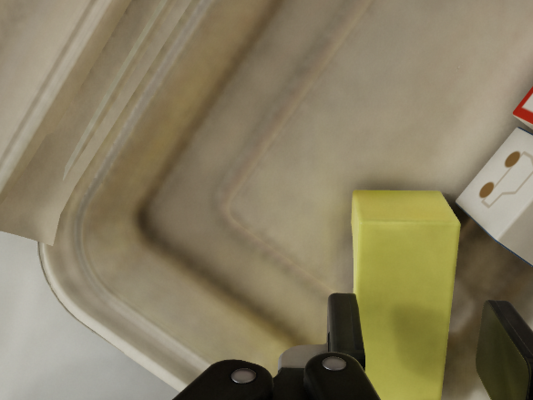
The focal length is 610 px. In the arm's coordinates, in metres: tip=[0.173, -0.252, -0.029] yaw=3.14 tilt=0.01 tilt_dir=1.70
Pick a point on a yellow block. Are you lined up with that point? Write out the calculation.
Yellow block: pixel (388, 254)
Spot straight below the gripper: (408, 314)
Offset right in the picture ~ -0.007 m
Offset up in the picture ~ 0.019 m
Picture right, in the arm's axes = (cos(yaw), sin(yaw)) = (cos(3.14), sin(3.14)) = (-1.000, 0.002)
Picture up, in the arm's axes = (-sin(yaw), cos(yaw)) = (-0.002, -1.000)
Move = offset right * picture right + offset up * picture up = -0.007 * (-1.000, 0.002) + 0.019 * (-0.002, -1.000) = (0.007, -0.019) m
New position = tip + move = (0.173, -0.252) + (0.007, -0.019) = (0.180, -0.271) m
Distance to move = sqrt(0.007**2 + (-0.019)**2) = 0.02025 m
Lined up (within 0.02 m)? 0.02025 >= 0.02, so no
